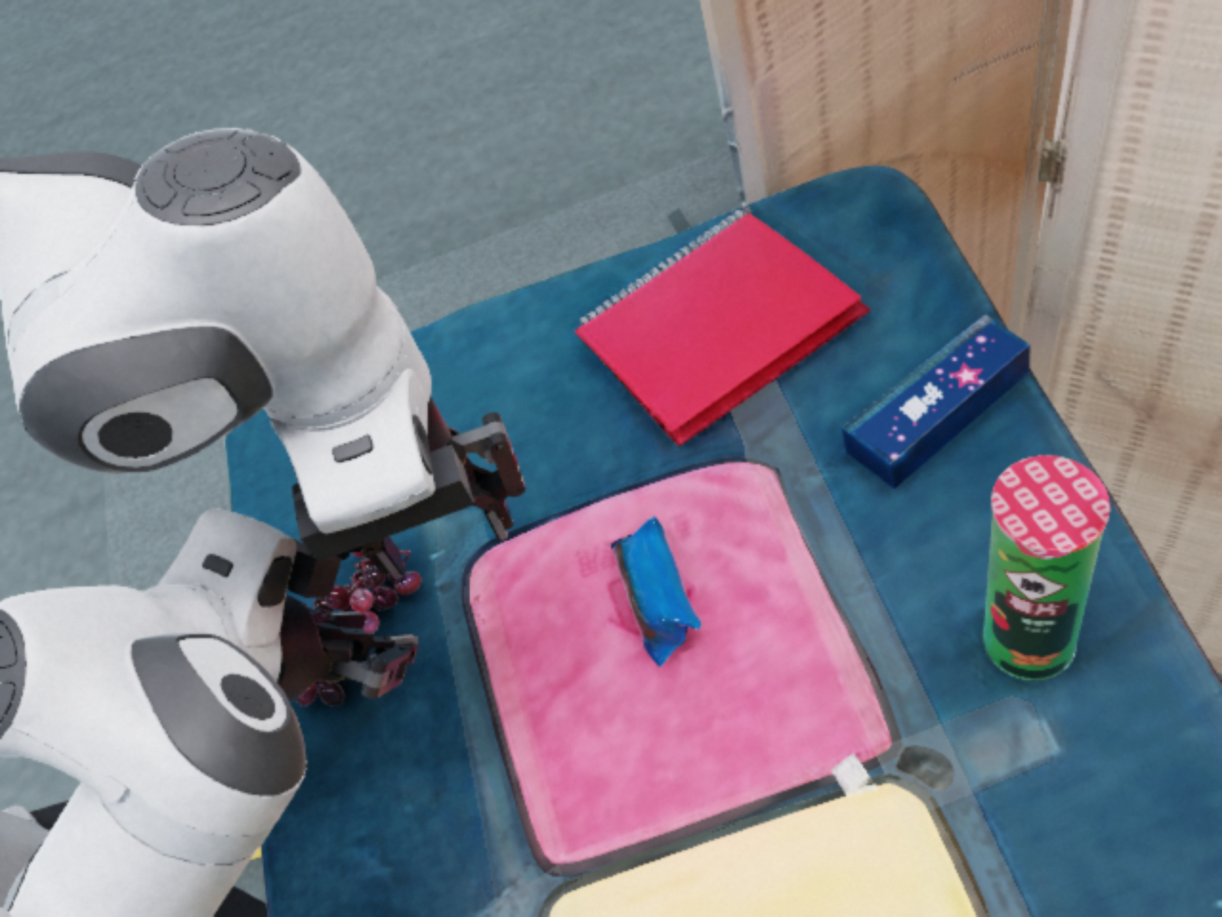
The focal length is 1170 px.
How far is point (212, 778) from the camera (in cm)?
56.6
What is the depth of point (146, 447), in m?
0.555
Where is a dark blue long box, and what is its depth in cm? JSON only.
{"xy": [961, 379], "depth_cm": 97.9}
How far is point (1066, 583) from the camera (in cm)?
73.7
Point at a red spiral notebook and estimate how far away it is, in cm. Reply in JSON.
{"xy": [718, 337], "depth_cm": 107.2}
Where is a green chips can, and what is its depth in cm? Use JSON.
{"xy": [1033, 639], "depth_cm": 80.6}
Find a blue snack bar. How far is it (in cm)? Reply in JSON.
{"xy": [650, 608], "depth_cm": 91.3}
